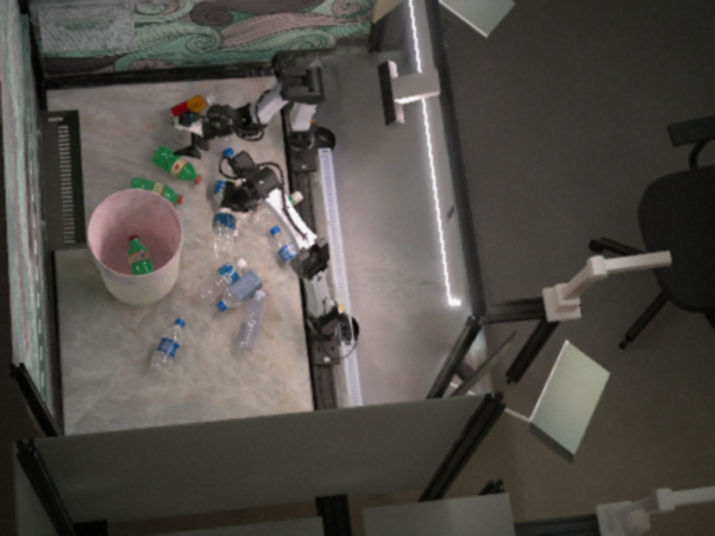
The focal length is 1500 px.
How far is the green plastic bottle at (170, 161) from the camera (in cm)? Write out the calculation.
Actual span ≈ 14.1 cm
Opposite edges: (154, 152), (195, 177)
Span in the image = √((195 - 154)² + (177 - 152)²) = 48 px
Distance from the camera = focal length · actual span / span in the image = 1500 · 14.1 / 48 = 440.6 cm
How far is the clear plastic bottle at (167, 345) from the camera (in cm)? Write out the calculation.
Actual span ≈ 14.1 cm
Opposite edges: (157, 368), (178, 325)
Span in the image = √((178 - 157)² + (368 - 325)²) = 48 px
Distance from the camera = focal length · actual span / span in the image = 1500 · 14.1 / 48 = 440.6 cm
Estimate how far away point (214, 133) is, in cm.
439.3
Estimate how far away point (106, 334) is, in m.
4.32
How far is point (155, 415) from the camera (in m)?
4.25
